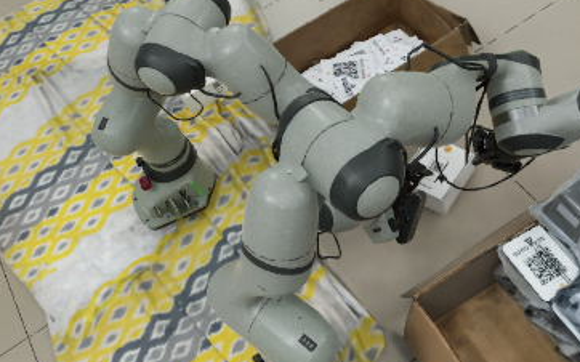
[request] Which is further off, pixel <98, 244> or pixel <196, 20>?
[reply] pixel <98, 244>
[request] quick q: pixel <261, 85> farther from cam than pixel <212, 156>? Reply YES or NO.
[reply] NO
[request] I wonder if the qr code card at <329, 68> is further away from the camera than pixel <561, 308>. Reply YES or NO.
[reply] YES
[request] In terms of distance to the camera, which is greater: pixel <103, 241> or pixel <162, 138>?
[reply] pixel <103, 241>
[request] What is the distance between the qr code card at <329, 68> and pixel <98, 244>, measured point to point?
[reply] 0.78 m
